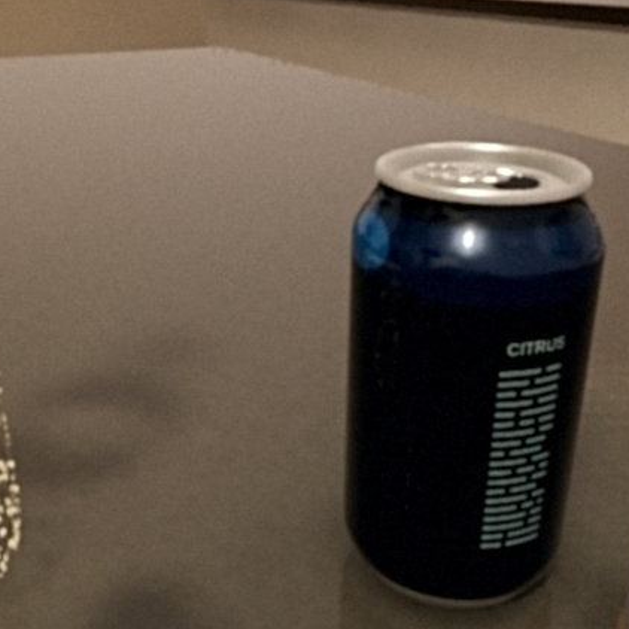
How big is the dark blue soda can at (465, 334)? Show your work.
Physical size ≈ 13.0 cm
Endpoints: (427, 603), (492, 144)
Size in pixels = √((492 − 427)² + (603 − 144)²) = 464 px
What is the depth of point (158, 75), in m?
1.307
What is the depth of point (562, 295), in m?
0.204
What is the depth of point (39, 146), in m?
0.827
